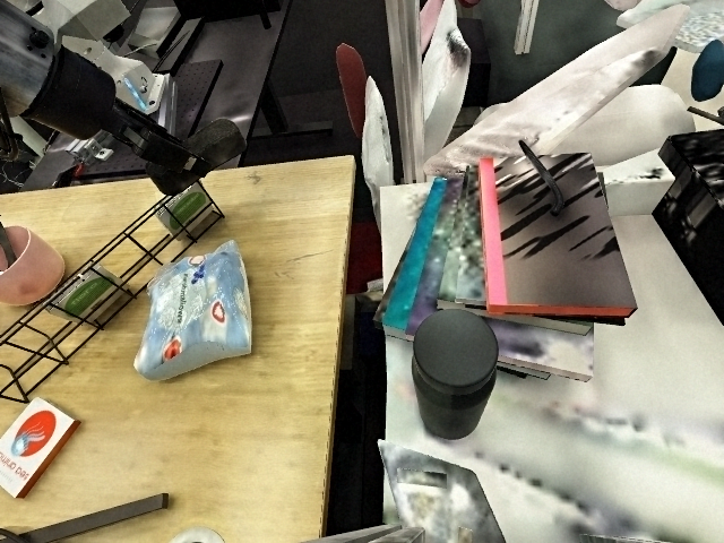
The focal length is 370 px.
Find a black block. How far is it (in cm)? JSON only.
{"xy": [208, 144], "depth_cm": 46.7}
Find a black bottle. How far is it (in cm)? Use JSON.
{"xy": [455, 382], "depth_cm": 28.8}
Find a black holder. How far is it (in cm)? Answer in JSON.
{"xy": [91, 267], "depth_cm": 52.5}
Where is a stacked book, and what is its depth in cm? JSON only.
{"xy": [522, 235], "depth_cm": 43.4}
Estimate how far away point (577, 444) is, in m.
0.445
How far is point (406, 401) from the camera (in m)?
0.506
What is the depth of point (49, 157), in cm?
100.6
